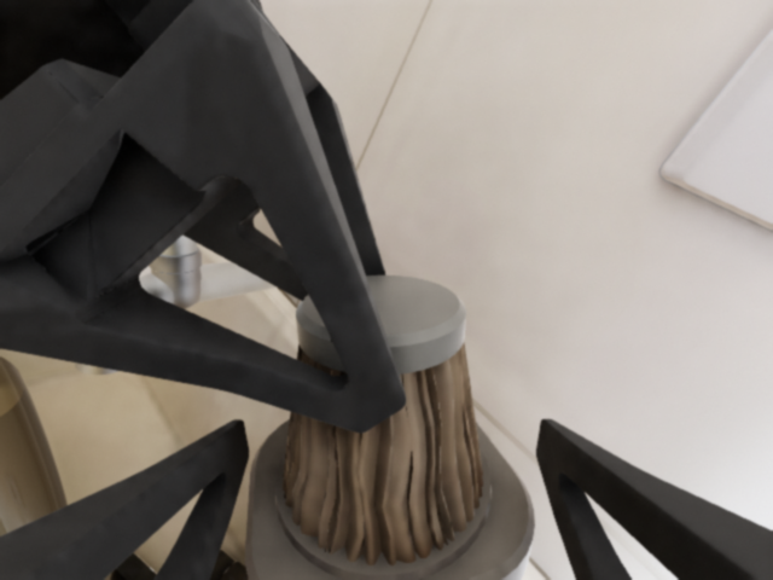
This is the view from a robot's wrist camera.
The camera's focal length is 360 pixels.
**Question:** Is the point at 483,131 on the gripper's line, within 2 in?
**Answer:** Nope.

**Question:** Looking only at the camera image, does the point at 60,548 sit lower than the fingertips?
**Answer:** Yep.

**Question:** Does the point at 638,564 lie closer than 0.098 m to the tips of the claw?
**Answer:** Nope.

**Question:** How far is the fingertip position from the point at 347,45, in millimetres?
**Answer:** roughly 289 mm

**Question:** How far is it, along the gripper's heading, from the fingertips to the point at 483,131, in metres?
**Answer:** It's 0.154 m.

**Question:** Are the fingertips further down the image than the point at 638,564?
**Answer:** Nope.

